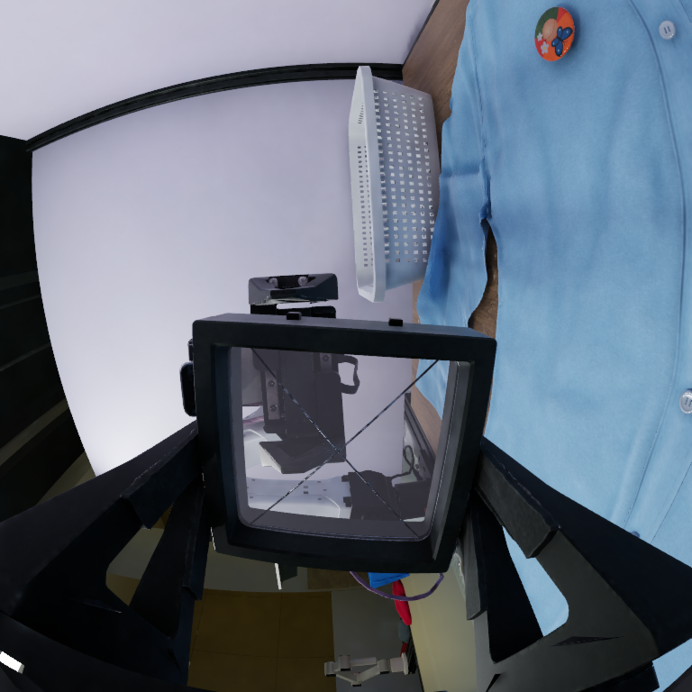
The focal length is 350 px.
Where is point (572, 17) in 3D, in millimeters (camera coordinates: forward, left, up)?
(121, -147, 213)

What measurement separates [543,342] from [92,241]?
897mm

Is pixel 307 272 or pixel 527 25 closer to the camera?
pixel 527 25

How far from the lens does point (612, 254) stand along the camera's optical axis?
0.516ft

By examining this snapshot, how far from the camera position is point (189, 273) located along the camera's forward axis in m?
0.70

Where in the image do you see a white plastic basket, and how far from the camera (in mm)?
(406, 123), 408 mm

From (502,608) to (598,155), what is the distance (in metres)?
0.23

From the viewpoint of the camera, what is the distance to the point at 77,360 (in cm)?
74.5

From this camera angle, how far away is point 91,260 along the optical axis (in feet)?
2.21

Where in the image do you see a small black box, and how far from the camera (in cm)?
[294,441], 9.0 cm

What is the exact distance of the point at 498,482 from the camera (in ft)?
0.22

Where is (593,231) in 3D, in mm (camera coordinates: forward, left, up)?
(172, -153, 71)

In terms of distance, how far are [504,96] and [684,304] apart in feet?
0.77

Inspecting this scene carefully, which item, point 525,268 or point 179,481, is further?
point 525,268

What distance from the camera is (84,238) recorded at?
25.84 inches

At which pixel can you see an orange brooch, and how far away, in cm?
(557, 37), 13.4 cm

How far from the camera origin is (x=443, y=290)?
453 millimetres

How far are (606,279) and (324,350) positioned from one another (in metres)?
0.18

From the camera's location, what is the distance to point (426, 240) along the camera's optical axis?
44.7 centimetres

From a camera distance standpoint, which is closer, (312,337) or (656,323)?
(312,337)
